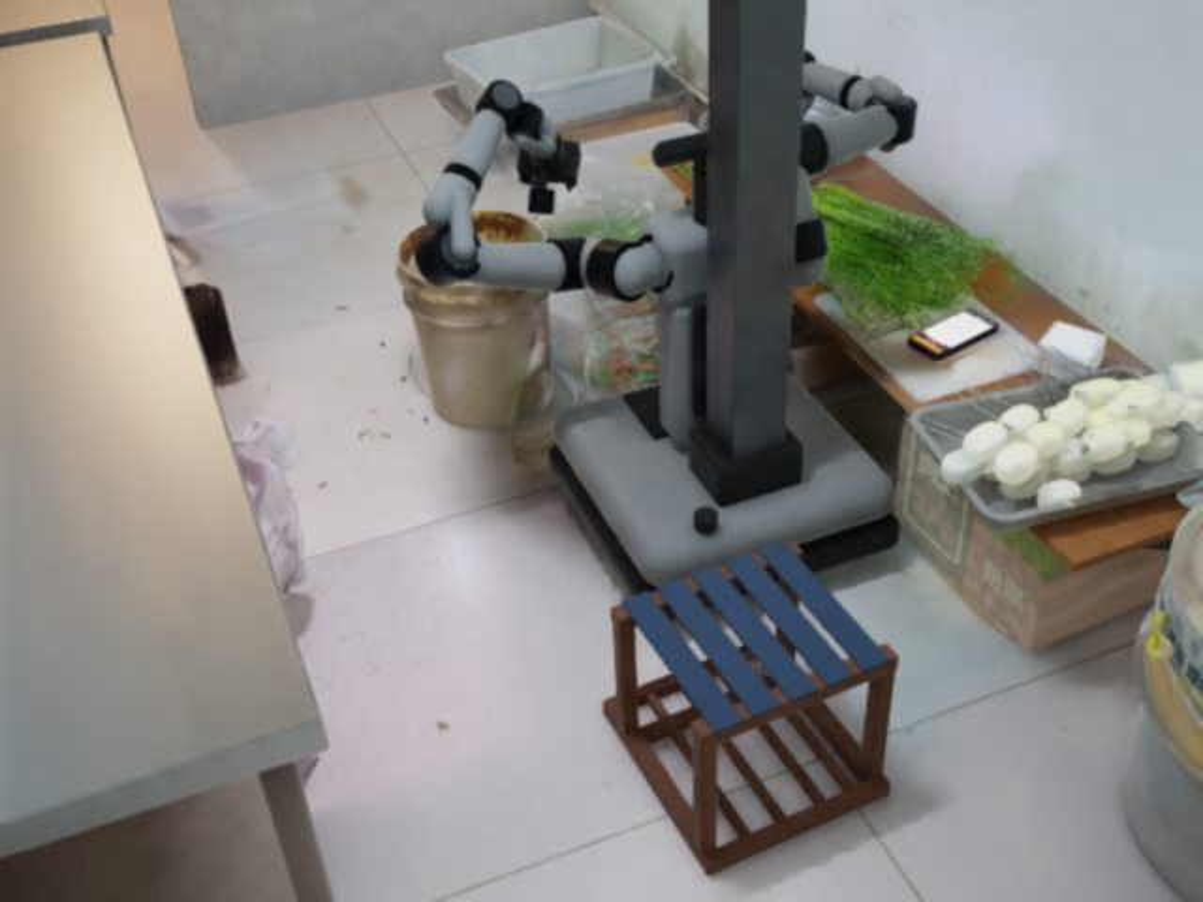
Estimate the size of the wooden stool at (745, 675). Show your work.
True span ~ 40.7 cm
Edge pixels: (699, 571), (814, 828)
Span in the image = sqrt((814 - 699)**2 + (828 - 571)**2) = 282 px
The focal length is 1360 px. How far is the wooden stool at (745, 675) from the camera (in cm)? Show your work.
Distance = focal length * true span / span in the image = 1360 * 40.7 / 282 = 196.3 cm
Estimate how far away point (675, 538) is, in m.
2.215
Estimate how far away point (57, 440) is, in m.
1.485
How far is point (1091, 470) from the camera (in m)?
2.097
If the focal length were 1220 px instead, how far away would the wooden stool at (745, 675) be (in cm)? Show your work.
Distance = focal length * true span / span in the image = 1220 * 40.7 / 282 = 176.1 cm
